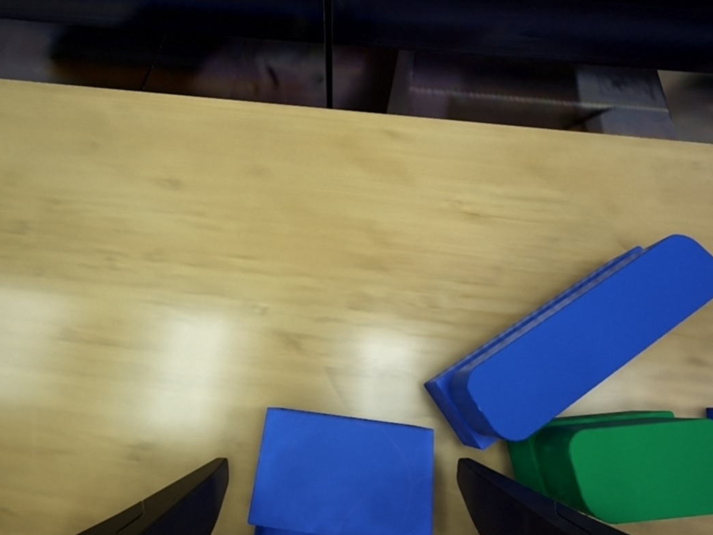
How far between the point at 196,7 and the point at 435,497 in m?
0.41

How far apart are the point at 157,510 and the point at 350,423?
6.5 cm

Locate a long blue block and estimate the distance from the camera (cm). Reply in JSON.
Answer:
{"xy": [531, 390], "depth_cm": 12.4}

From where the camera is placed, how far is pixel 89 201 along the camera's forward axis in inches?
7.23

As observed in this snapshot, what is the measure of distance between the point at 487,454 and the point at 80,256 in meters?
0.23

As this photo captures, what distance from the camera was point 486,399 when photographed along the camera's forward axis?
0.12 meters

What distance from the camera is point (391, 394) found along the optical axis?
0.514 feet

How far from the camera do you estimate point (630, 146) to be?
0.23 metres

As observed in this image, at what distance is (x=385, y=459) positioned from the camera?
0.385 feet

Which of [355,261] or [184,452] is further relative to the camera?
[355,261]

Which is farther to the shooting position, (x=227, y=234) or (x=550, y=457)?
(x=227, y=234)

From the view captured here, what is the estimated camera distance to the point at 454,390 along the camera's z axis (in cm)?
13.5

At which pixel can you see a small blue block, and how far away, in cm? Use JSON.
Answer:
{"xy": [377, 512], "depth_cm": 11.1}

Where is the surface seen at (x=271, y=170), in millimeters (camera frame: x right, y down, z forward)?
(-53, -58, 202)

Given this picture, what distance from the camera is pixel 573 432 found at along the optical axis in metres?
0.12

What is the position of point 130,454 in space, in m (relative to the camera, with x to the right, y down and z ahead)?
(-0.101, 0.084, 0.135)

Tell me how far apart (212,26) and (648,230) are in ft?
1.26

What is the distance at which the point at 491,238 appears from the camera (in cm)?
19.6

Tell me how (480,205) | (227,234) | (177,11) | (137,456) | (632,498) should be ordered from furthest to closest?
(177,11)
(480,205)
(227,234)
(137,456)
(632,498)
